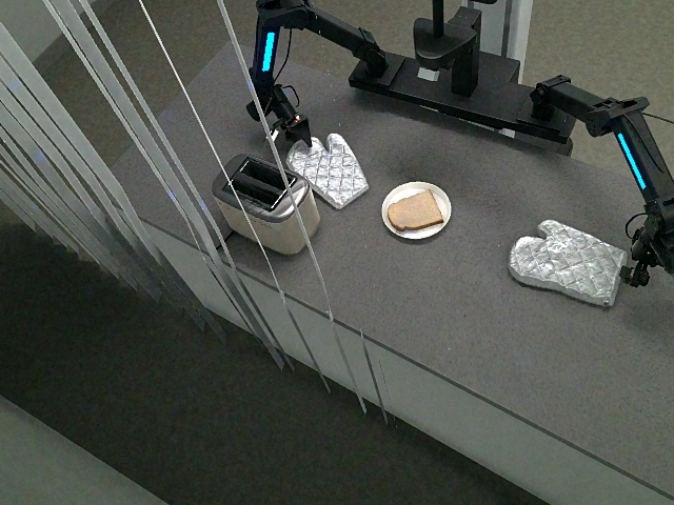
what is distance of the bread slice near <428, 215> to the camera
(a) 0.92 m (b) 1.68 m
b

How far does the camera sit from the grey curtain near <87, 154>?
(a) 2.45 m (b) 4.17 m (c) 1.44 m (d) 7.09 m
c

From the grey curtain near <87, 154>, how far is the silver oven mitt near <304, 159>?
(a) 0.30 m (b) 0.43 m (c) 0.21 m (d) 0.61 m
d

distance from camera to the white plate near <399, 192>?
(a) 1.06 m (b) 1.75 m (c) 0.65 m (d) 0.39 m
b

Work out how far the surface at <299, 161> is from the camera's viewpoint.
(a) 1.81 m (b) 0.85 m (c) 0.40 m
a

At what distance from the camera does the surface at <114, 398> appear?
(a) 2.44 m (b) 4.84 m
a

